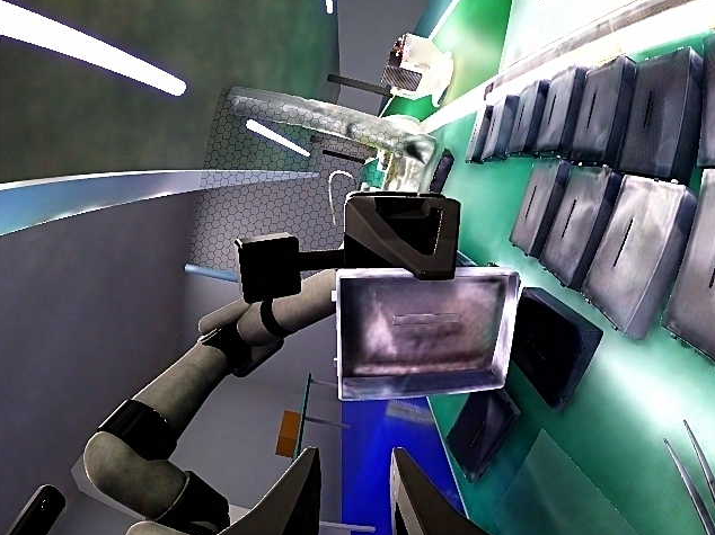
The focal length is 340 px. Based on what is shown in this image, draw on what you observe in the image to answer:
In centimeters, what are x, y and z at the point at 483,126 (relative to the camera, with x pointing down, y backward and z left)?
(-17.5, -37.0, -15.6)

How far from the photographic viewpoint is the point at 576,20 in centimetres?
19.7

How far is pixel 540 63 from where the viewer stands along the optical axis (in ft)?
0.869

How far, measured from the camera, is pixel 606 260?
0.506 ft

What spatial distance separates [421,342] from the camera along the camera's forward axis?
5.82 inches

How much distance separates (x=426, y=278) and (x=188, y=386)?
0.390m

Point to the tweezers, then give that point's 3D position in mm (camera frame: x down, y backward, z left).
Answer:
(676,460), at (80, -77, -133)

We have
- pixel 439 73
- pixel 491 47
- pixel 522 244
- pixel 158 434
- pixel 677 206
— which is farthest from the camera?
pixel 439 73

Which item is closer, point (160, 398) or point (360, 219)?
point (360, 219)

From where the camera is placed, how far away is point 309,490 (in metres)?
0.061

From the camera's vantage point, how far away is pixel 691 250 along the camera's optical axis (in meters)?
0.097

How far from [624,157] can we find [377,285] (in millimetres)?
167

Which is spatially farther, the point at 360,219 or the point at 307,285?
the point at 307,285

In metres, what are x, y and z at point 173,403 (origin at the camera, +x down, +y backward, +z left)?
(0.169, -0.349, 0.229)

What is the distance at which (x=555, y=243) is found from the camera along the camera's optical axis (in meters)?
0.206

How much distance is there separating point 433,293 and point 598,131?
0.529ft

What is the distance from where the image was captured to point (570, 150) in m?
0.204

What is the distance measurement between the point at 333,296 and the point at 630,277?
147 millimetres
